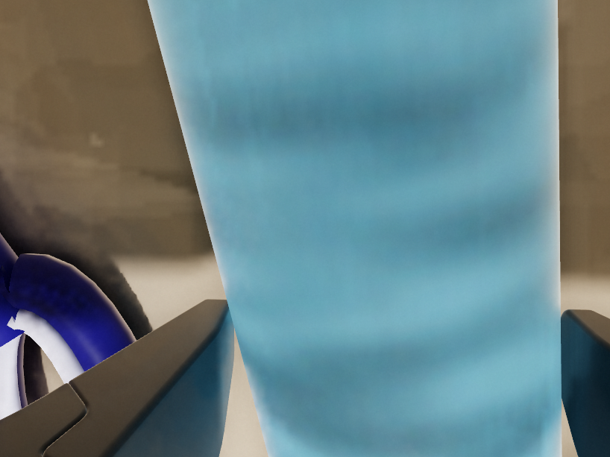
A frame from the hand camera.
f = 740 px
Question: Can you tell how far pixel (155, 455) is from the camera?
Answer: ~2.9 inches

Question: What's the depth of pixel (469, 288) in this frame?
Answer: ~3.3 inches

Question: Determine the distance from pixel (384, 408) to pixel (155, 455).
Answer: ~1.1 inches

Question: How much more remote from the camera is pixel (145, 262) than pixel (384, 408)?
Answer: ~2.0 inches

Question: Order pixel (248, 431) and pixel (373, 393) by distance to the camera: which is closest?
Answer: pixel (373, 393)

